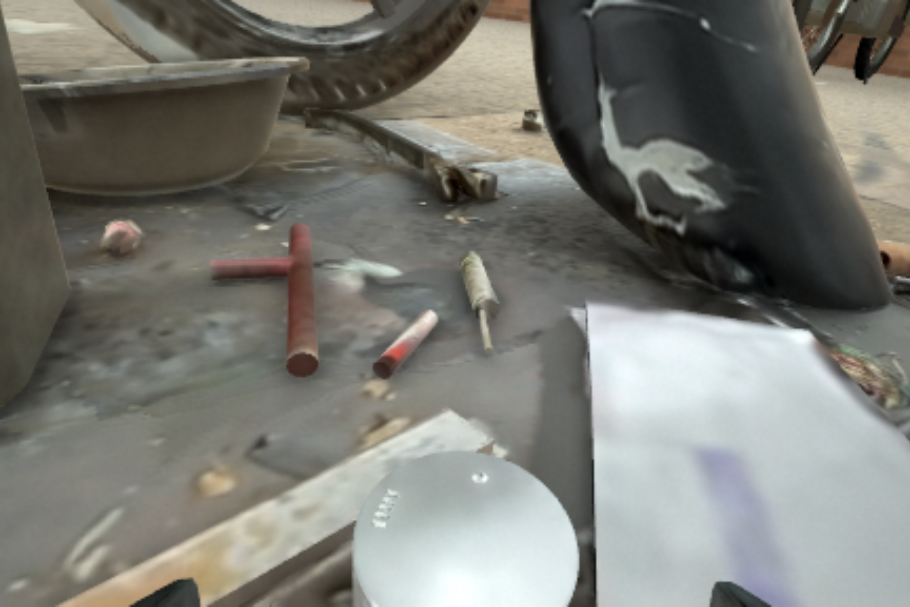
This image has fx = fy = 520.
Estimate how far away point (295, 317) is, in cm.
25.5
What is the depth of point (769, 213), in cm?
33.7
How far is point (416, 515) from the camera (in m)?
0.13
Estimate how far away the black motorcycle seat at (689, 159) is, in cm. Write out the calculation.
Physical size ~ 16.6 cm
Edges: (589, 195), (824, 111)
Size in pixels = sqrt((824 - 589)**2 + (195 - 111)**2) = 250 px
Depth = focal length * physical size / size in pixels = 520 * 16.6 / 250 = 34.5 cm
